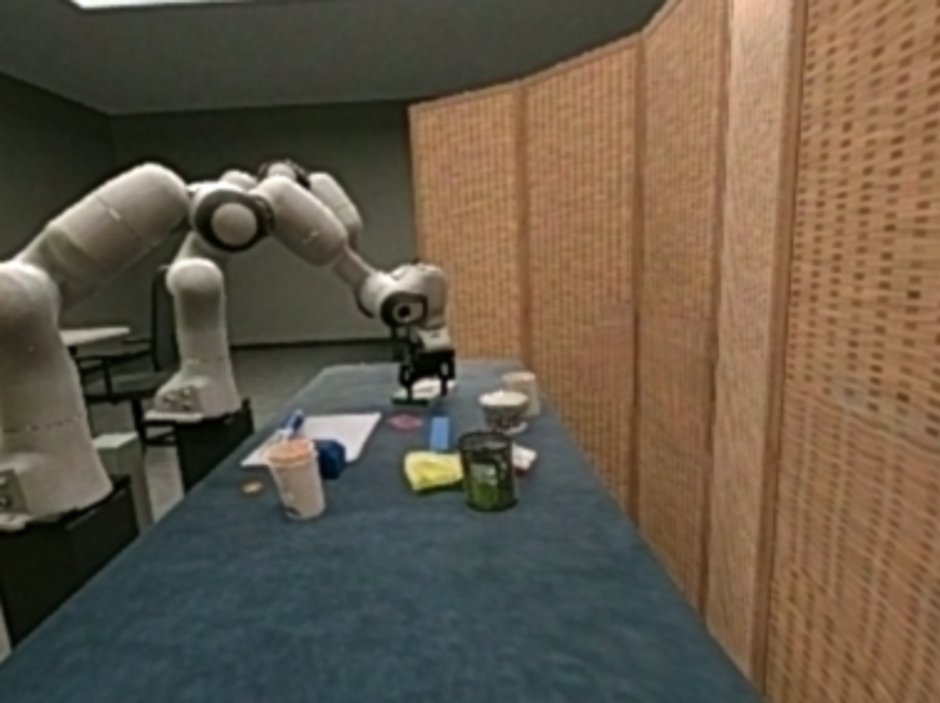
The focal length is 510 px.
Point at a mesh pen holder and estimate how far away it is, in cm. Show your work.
Position in the image: (493, 468)
Endpoints: (484, 429), (488, 511)
Span in the image = sqrt((488 - 484)^2 + (511 - 429)^2) = 82 px
Real span: about 13.0 cm
Depth = focal length * real span / span in the image = 510 * 13.0 / 82 = 80.9 cm
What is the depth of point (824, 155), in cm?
59.1
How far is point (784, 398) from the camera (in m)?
0.685
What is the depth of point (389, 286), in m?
1.130
